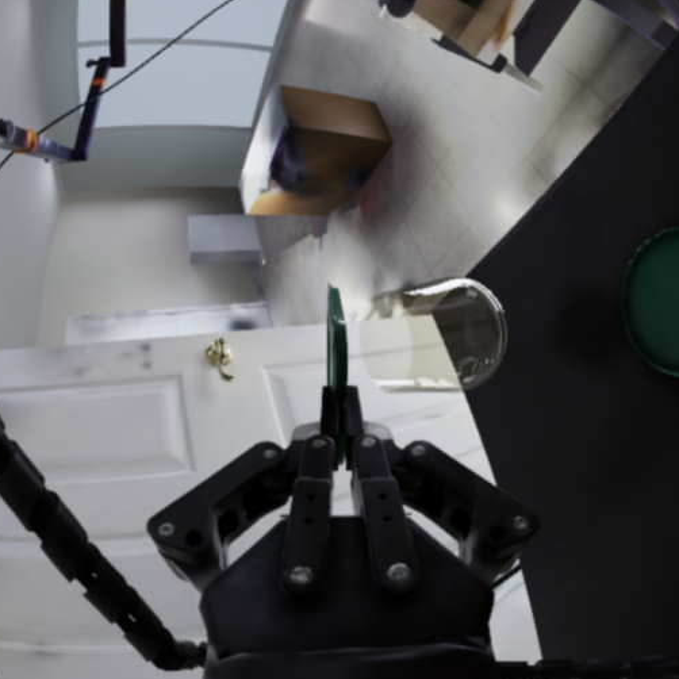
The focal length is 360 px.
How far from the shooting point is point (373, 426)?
15.1cm

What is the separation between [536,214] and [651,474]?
20.3 centimetres

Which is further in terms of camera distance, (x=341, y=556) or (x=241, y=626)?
(x=341, y=556)

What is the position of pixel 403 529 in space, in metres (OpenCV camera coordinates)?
(0.019, 0.055, 0.095)

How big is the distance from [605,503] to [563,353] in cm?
11.8

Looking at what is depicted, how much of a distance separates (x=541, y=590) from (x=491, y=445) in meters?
0.152

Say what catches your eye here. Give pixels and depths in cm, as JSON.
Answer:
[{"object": "clear glass jar", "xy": [444, 346], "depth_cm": 22.8}]

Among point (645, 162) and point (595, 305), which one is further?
point (595, 305)

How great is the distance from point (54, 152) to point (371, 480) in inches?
19.74

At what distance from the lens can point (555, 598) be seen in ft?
0.730

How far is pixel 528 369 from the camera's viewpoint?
0.855 feet

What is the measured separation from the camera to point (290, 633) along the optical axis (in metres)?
0.070

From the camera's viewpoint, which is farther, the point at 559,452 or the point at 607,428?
the point at 559,452

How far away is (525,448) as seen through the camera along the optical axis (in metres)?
0.266

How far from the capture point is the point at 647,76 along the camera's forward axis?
0.124 metres

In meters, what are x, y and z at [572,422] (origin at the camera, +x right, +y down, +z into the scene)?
(0.171, 0.063, 0.224)

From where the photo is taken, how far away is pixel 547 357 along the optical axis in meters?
0.243

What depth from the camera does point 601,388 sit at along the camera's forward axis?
20.2 centimetres
